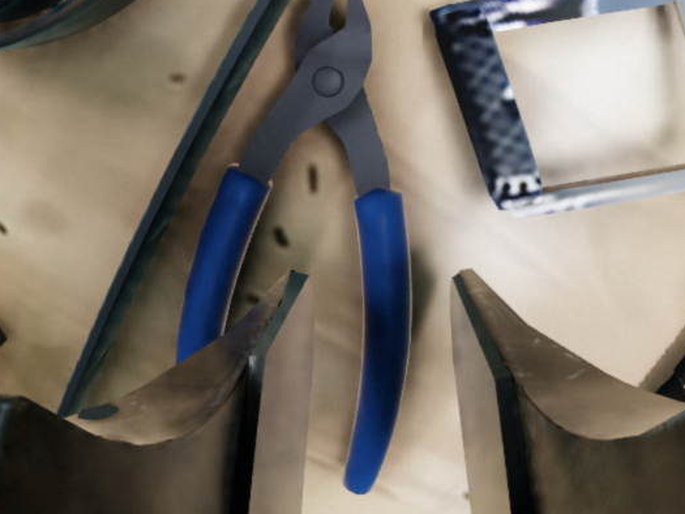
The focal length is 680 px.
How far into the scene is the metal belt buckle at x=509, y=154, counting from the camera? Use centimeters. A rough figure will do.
It's 14 centimeters away.
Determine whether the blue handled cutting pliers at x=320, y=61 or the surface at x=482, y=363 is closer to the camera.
The surface at x=482, y=363 is the nearer one.
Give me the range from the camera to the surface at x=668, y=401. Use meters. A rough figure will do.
Roughly 0.07 meters.
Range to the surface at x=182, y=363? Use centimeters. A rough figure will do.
That's 10 centimeters.
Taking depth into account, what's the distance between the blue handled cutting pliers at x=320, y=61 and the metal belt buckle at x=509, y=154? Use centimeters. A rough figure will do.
Estimated: 4 centimeters.
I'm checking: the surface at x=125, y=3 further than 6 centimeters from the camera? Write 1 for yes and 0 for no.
1
